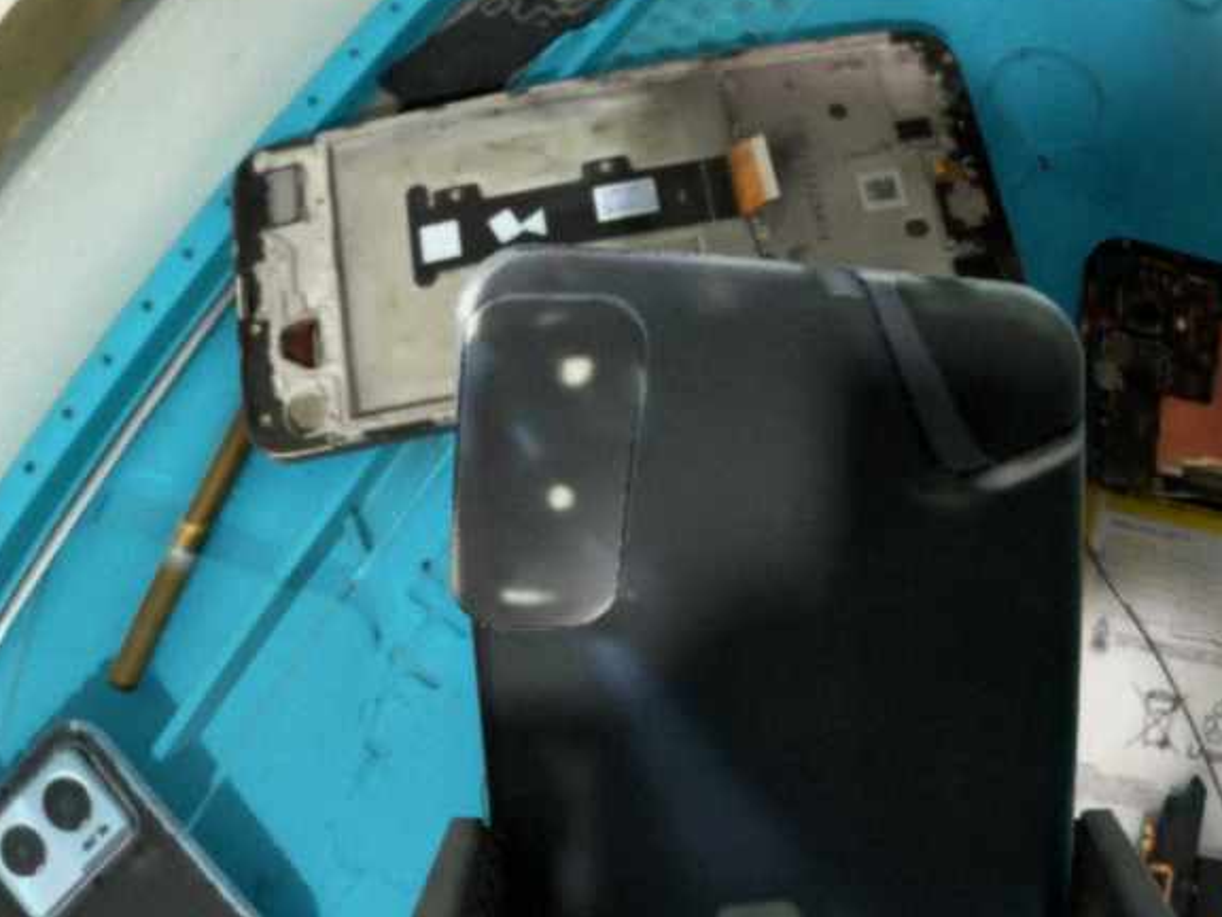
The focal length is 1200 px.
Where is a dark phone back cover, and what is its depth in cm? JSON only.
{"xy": [694, 578], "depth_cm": 14.6}
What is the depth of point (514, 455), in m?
0.145
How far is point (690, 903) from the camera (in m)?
0.153
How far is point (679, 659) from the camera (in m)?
0.148
